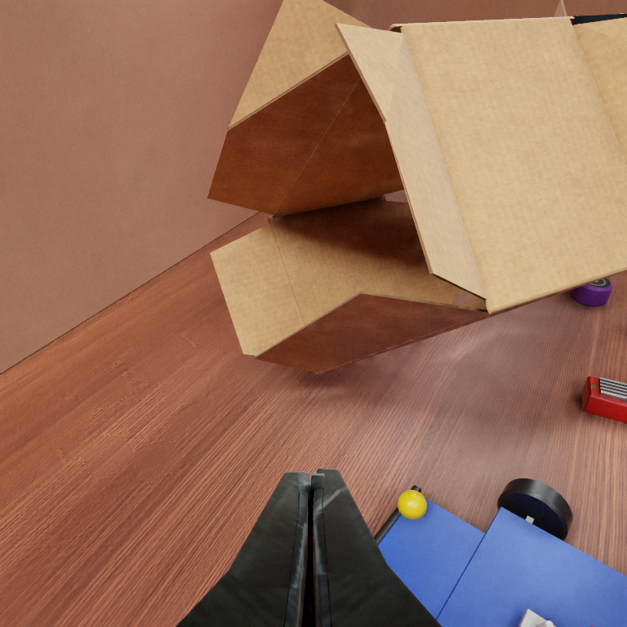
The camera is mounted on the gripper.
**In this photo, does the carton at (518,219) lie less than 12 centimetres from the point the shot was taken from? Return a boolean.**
false

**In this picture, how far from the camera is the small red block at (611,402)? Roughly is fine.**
It's roughly 48 centimetres from the lens.

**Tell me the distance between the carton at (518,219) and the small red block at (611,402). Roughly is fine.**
Around 31 centimetres.

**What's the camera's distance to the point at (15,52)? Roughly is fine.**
About 45 centimetres.

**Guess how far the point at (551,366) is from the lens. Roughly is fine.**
About 56 centimetres from the camera.

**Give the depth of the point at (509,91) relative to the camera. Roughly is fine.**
Roughly 27 centimetres.

